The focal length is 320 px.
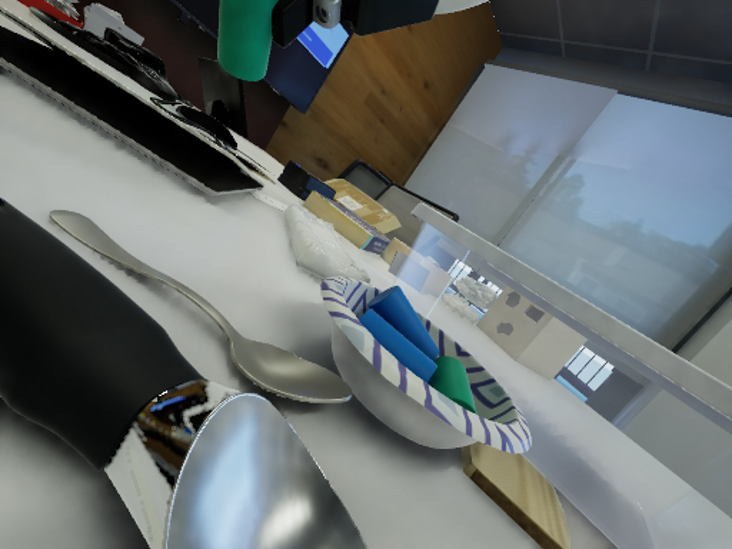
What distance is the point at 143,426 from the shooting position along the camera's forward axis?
69mm

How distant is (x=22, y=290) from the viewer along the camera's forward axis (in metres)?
0.081

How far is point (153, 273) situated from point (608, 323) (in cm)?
27.2

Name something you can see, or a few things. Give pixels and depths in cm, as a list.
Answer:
- green cylinder (240,37): 17.3 cm
- silver spoon (319,385): 15.0 cm

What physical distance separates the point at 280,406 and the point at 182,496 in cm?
7.7

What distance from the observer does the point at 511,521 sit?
16.7 cm

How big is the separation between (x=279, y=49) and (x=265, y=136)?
1.488 ft

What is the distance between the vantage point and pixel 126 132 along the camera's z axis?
12.90 inches

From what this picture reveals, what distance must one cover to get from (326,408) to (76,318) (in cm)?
10.6

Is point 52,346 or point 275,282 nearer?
point 52,346

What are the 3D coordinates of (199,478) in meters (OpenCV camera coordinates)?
(-0.035, 0.043, 0.068)

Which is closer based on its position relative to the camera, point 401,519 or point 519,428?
point 401,519

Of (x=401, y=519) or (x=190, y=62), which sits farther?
(x=190, y=62)

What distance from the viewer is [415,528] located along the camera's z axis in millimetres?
124

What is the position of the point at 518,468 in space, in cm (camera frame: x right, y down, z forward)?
(9.8, 12.4, 20.7)

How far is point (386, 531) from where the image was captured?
0.115 meters

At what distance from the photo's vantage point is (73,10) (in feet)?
3.637

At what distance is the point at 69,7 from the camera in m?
1.101
